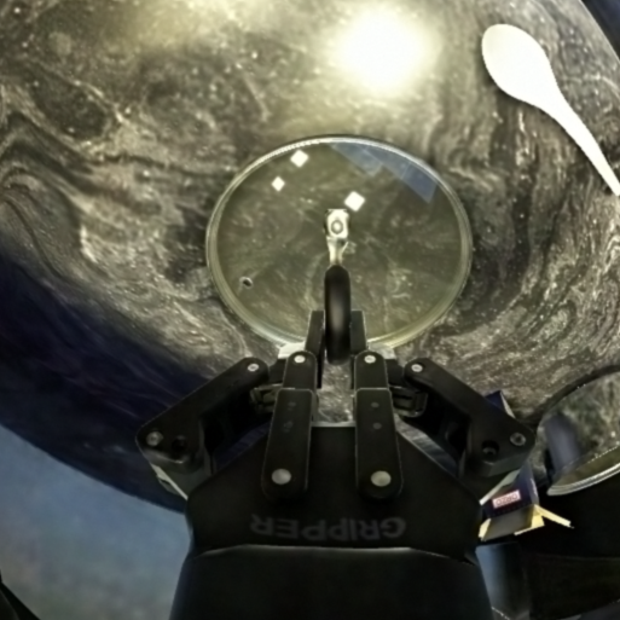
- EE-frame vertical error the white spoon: 136 mm up.
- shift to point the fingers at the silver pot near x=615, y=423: 284 mm right / 147 mm down.
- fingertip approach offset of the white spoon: 26 mm.
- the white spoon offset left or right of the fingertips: 92 mm right.
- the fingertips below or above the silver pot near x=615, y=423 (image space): Above.
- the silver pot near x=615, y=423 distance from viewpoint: 253 mm.
